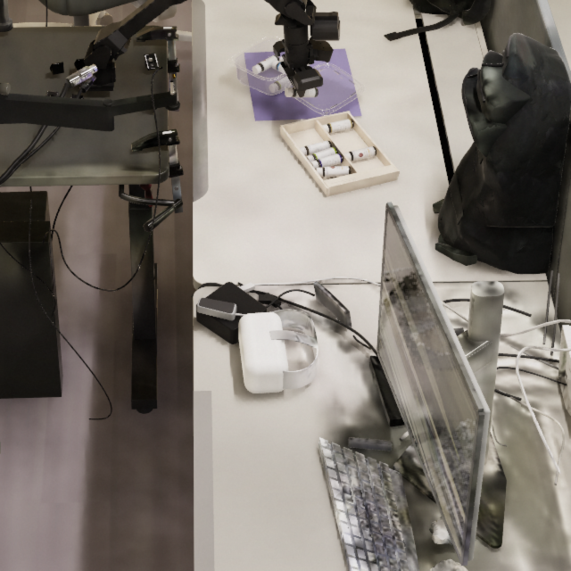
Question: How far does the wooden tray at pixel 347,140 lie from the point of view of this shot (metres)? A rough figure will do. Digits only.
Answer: 4.3

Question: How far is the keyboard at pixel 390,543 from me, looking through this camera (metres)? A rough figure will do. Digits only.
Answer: 3.2

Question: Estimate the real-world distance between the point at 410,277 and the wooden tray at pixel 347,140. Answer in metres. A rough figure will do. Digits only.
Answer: 1.2

